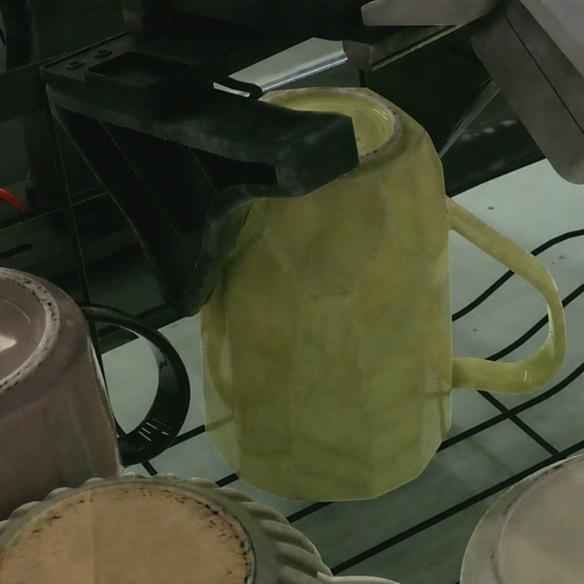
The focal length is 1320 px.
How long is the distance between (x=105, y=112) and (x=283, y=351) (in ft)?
0.314

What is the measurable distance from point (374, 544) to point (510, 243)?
0.362ft

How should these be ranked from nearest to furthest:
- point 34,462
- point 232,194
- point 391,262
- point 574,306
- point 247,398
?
point 232,194 → point 34,462 → point 391,262 → point 247,398 → point 574,306

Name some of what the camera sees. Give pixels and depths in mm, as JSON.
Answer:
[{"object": "light green cup", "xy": [319, 325], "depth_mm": 379}, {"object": "black wire dish rack", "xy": [15, 94], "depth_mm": 392}]

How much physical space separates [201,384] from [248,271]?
0.476 feet

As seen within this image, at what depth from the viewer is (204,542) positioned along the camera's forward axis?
0.985ft

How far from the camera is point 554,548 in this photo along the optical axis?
0.877ft

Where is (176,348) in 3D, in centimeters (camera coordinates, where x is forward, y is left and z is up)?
(53.6, 4.7, -2.3)

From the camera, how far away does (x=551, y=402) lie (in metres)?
0.495

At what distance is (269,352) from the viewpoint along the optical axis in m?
0.390

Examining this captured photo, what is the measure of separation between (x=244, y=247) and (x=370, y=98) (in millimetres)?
62

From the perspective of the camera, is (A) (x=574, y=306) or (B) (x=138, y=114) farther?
(A) (x=574, y=306)

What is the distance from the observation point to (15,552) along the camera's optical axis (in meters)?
0.299

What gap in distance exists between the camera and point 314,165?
0.932ft

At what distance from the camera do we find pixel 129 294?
22.54 inches

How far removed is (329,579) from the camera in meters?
0.307

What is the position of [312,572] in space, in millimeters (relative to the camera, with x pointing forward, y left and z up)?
(306, -5, -65)

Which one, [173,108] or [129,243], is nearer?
[173,108]
